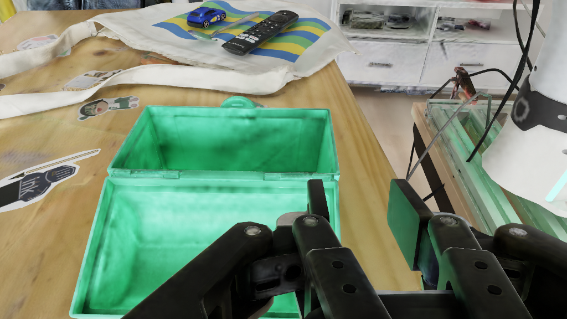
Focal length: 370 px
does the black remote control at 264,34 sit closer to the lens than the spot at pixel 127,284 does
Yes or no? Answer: no
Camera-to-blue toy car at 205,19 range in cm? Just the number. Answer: 56.2
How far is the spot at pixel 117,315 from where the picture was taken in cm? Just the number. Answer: 18.2
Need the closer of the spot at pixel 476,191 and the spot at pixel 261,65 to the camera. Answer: spot at pixel 261,65
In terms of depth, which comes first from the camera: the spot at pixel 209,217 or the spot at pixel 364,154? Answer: spot at pixel 209,217
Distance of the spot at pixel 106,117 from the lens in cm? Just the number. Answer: 37.9
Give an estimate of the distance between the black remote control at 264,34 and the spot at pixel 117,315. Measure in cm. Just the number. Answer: 42.1
